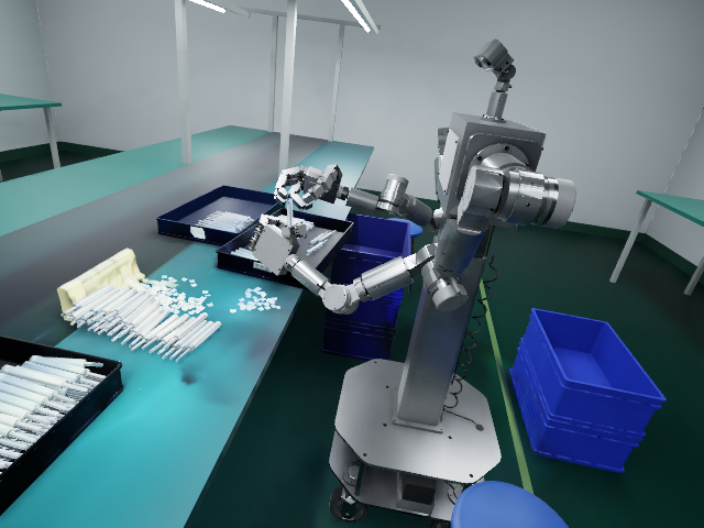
[request] please estimate depth for the spot at x=354, y=316
[feet] Tell me briefly.
[reply] Roughly 7.2 ft from the viewpoint.
[request] Which of the spot at x=194, y=232 and the spot at x=506, y=54 is at the front, depth-wise? Answer in a sentence.
[reply] The nearer one is the spot at x=506, y=54.
[request] how much behind the spot at x=484, y=452 is the spot at x=345, y=246
[feet] Answer in a sentence.
[reply] The spot at x=345, y=246 is farther by 4.2 ft.
[request] Depth to the spot at x=78, y=404, please. [feet] Tell me briefly.
[reply] Depth: 2.2 ft.
[request] For this image, determine the depth of the spot at x=536, y=199. [feet] Tell me briefly.
[reply] Maybe 2.2 ft.
[request] So how far is the spot at x=506, y=54 from the spot at x=345, y=246 (feet)? Answer in a sentence.
[reply] It's about 5.8 ft.
